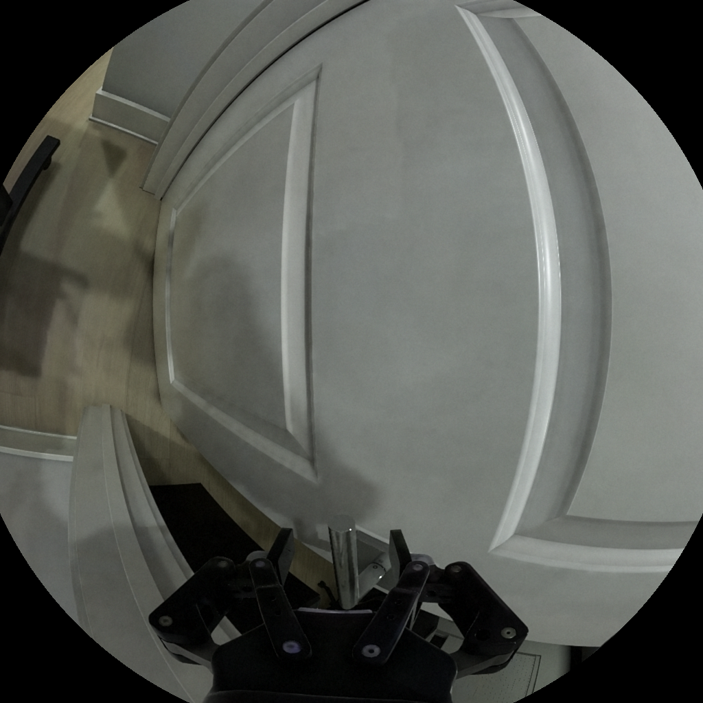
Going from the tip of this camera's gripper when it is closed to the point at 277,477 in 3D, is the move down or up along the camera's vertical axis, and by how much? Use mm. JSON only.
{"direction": "down", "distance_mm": 36}

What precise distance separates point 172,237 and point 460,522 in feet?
2.709

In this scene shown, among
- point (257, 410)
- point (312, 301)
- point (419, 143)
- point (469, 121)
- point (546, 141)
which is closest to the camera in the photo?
point (546, 141)

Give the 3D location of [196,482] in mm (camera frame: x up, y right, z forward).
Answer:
(-545, -645, 883)

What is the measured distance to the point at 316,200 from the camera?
0.701 ft

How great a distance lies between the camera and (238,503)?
1.044 m

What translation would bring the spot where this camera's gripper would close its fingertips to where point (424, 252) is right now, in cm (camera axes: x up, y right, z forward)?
(18.5, 5.4, 1.5)

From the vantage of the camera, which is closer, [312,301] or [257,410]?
[312,301]

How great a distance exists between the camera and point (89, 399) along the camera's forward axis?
1.849 feet

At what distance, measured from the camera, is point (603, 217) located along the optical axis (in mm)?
88

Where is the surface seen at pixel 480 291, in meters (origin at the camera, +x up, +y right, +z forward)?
(0.035, 0.075, 0.141)

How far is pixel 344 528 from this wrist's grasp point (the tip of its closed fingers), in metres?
0.008

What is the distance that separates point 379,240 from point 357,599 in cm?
29.2

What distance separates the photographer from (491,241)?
0.434 ft

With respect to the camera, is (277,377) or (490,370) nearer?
(490,370)

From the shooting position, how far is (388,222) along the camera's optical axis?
17.3 centimetres

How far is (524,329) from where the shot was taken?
12.7 cm

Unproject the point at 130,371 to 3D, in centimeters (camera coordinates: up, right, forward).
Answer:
(-6.9, -75.2, 69.0)

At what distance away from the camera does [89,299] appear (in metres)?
0.549

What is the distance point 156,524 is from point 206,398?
256 millimetres

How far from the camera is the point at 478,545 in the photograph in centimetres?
14.8

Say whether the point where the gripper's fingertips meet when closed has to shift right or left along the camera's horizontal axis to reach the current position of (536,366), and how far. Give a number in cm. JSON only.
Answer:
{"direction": "right", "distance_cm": 11.0}

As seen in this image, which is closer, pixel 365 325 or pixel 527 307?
pixel 527 307

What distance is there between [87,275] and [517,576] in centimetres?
113.7

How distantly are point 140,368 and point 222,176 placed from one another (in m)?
0.724

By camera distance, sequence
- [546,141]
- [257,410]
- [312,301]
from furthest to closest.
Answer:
1. [257,410]
2. [312,301]
3. [546,141]

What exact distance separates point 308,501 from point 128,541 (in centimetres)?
24.4
